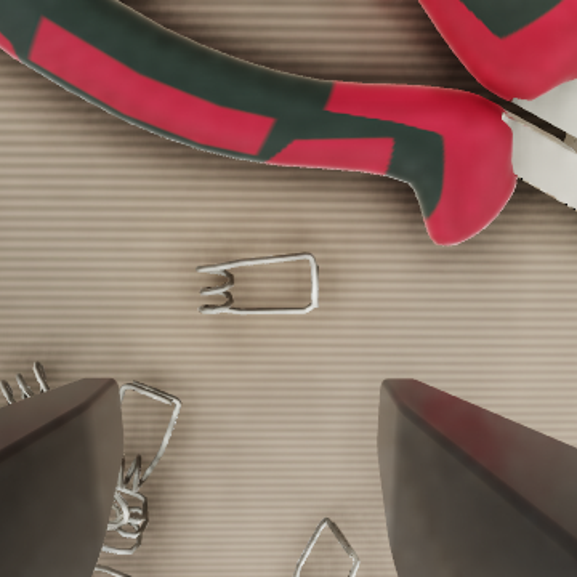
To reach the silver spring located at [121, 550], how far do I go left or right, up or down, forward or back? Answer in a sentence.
Travel 1.1 inches left, 2.3 inches down and 1.6 inches forward.
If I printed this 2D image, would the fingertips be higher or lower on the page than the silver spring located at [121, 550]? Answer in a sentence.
In the 2D image, the fingertips appear higher than the silver spring located at [121, 550].
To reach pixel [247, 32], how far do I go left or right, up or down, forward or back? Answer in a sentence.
Travel 0.1 inches left, 1.5 inches up and 1.9 inches forward.
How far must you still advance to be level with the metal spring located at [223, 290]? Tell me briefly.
About 1.6 inches, forward only.
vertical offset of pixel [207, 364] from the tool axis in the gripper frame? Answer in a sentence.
The up/down move of the end effector in its own frame that lines it up with pixel [207, 364] is 0.9 inches down.
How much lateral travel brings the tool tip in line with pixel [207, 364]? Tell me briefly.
0.4 inches left.
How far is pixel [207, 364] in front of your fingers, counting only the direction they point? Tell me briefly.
1.9 inches or so.
